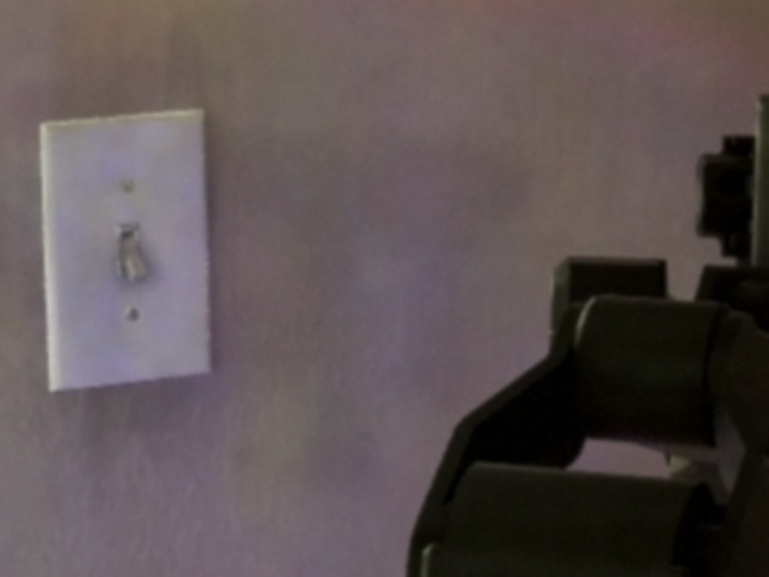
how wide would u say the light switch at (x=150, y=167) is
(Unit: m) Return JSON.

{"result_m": 0.08}

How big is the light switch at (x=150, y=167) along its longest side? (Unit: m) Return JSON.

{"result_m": 0.12}

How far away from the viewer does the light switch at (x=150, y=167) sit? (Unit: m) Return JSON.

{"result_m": 1.54}

